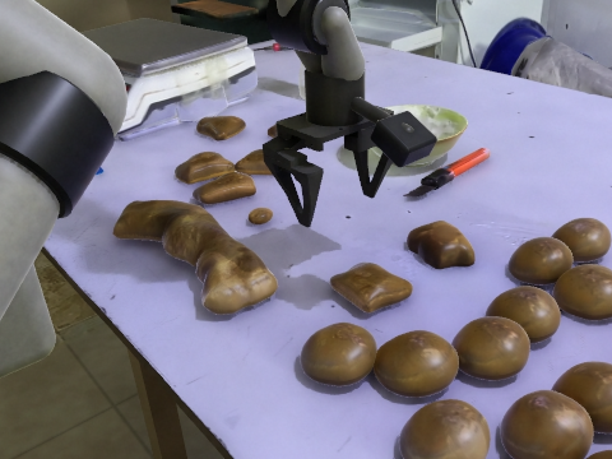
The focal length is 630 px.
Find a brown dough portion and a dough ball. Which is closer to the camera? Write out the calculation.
Brown dough portion: at (457, 249), depth ~ 67.0 cm
Dough ball: at (528, 431), depth ~ 44.2 cm
Comparison: 44.2 < 67.0
Closer to the camera: dough ball
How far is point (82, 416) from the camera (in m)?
1.776
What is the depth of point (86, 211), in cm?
82.8
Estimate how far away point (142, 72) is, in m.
1.034
